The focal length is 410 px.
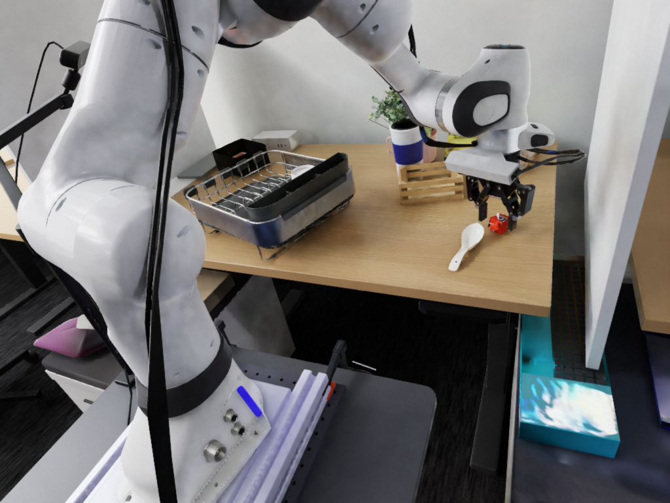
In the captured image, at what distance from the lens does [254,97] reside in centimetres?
163.2

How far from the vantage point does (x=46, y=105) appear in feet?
2.806

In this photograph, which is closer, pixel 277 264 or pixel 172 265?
pixel 172 265

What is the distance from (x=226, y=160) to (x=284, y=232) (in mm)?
640

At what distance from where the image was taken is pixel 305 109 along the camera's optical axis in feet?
5.159

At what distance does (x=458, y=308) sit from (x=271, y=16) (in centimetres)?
57.8

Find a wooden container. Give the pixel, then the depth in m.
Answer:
[436, 192], 1.037 m

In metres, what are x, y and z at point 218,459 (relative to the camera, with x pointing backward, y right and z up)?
(-0.520, -0.146, -0.261)

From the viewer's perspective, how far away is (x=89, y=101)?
0.382 metres

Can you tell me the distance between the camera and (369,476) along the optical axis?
57.4 centimetres

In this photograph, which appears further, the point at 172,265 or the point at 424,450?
the point at 424,450

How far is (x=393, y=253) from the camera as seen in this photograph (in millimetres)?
905

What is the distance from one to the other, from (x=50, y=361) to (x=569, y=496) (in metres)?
1.225

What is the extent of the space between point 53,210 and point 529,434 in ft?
2.457

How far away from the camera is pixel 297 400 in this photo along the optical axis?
2.071 ft

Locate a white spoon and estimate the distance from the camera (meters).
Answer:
[467,238], 0.891 meters

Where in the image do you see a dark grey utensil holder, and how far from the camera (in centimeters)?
(334,169), 96.9 centimeters

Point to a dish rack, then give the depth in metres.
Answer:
(234,216), 0.923 metres

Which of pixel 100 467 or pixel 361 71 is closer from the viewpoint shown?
pixel 100 467

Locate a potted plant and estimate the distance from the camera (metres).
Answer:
(396, 107), 1.124 metres

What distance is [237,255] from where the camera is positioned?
101.8 centimetres

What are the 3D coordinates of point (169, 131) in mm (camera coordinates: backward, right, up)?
(-412, -165, 119)
